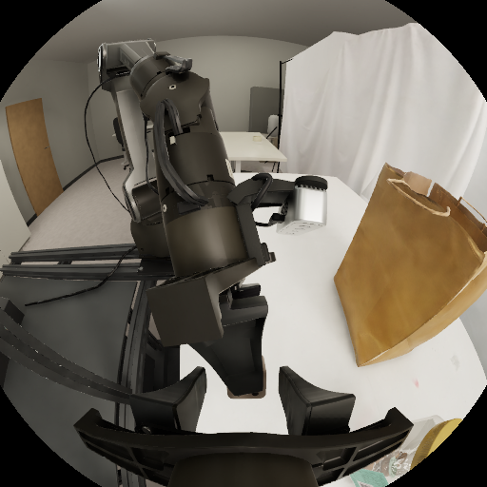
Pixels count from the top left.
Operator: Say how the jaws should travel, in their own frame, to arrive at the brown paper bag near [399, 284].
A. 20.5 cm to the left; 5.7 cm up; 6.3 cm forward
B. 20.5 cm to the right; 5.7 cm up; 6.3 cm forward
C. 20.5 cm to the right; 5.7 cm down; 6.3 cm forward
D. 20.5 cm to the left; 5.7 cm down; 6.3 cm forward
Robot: B.
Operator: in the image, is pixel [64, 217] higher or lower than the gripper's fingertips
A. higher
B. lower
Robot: A.
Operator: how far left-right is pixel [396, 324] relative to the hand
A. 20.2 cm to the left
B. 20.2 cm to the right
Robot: B.
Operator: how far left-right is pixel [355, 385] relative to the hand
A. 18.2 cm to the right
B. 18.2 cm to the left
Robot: A.
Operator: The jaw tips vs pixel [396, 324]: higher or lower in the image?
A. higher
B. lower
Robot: B.
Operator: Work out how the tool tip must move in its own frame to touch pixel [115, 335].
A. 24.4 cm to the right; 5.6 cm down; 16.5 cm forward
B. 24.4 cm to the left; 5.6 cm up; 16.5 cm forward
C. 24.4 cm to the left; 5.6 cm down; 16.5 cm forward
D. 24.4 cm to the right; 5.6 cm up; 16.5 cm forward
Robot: C.
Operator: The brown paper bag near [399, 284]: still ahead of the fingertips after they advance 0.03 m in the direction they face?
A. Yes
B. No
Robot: A.
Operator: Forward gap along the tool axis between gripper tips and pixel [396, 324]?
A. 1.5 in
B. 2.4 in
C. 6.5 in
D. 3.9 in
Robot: B.
